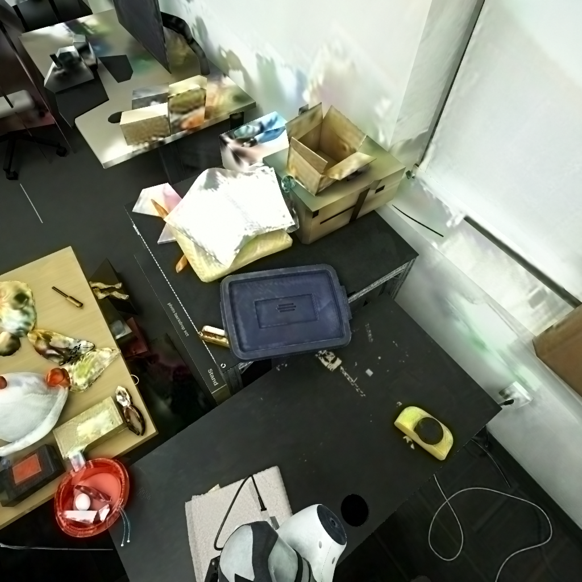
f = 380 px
Estimate the distance that separates the small carton near (95, 421) and the yellow block near (430, 428).
Around 35 in, point to point.
Guess how far the black box near (45, 460) is from the lens.
The camera is 38 in from the black box near (45, 460).
What's the distance to the dark blue bin lid near (249, 304) from the camera position?
The depth is 45 in.
How much more remote from the camera is the open carton near (331, 146) than the small carton near (95, 421)?
10 in more distance.
Which one is less deep in the scene, the yellow block near (430, 428) or the spot at (91, 316)?
That would be the yellow block near (430, 428).
Estimate the distance between the camera and the white plush near (20, 422).
Looks like 37 in.
Does the spot at (333, 393) or the spot at (232, 132) sit farther from the camera?
the spot at (232, 132)
